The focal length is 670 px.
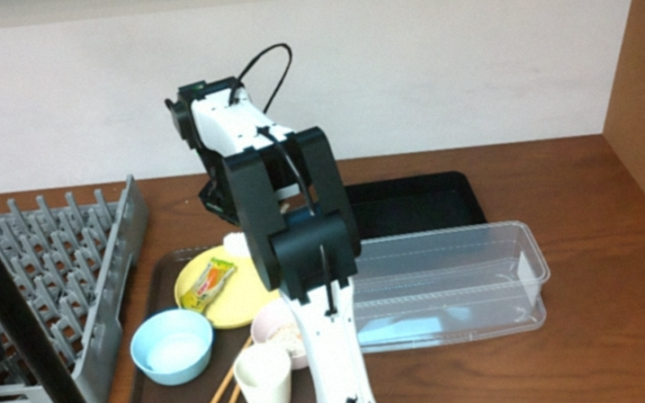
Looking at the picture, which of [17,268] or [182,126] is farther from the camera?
[17,268]

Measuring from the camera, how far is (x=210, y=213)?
1.281 m

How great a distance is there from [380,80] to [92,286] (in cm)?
64.2

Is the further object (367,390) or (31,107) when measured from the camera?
(31,107)

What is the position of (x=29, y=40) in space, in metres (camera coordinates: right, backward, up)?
(-0.515, -1.189, 0.283)

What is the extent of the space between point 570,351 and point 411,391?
244 mm

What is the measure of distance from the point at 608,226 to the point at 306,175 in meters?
0.749

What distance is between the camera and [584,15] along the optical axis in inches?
47.64

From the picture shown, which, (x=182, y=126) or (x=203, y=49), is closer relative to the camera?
(x=182, y=126)

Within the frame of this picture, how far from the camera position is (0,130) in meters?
1.301

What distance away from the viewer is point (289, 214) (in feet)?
1.944

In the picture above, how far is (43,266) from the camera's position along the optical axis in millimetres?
1178

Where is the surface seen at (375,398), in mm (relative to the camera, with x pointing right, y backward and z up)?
(75, -928, -278)

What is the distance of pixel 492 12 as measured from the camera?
1.197 meters

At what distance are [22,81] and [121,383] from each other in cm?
60.6

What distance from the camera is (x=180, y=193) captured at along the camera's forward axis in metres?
1.337

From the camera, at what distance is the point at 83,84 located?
1247 millimetres
